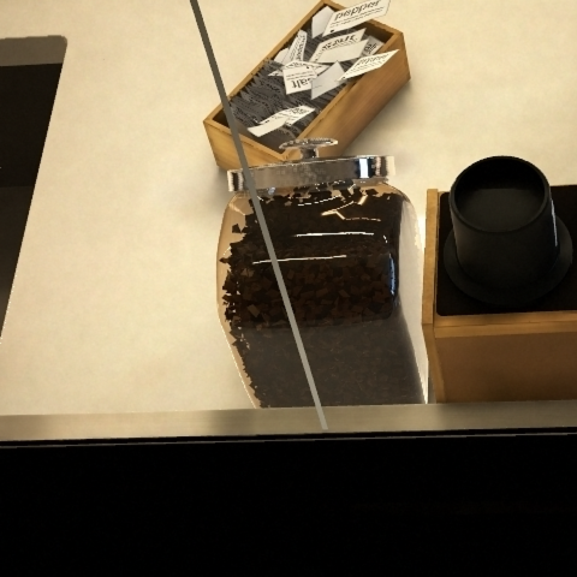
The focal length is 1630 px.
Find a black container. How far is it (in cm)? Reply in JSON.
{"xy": [494, 198], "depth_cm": 108.0}
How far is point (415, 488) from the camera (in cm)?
122.8
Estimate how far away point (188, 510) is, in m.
1.16
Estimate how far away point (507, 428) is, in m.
1.16
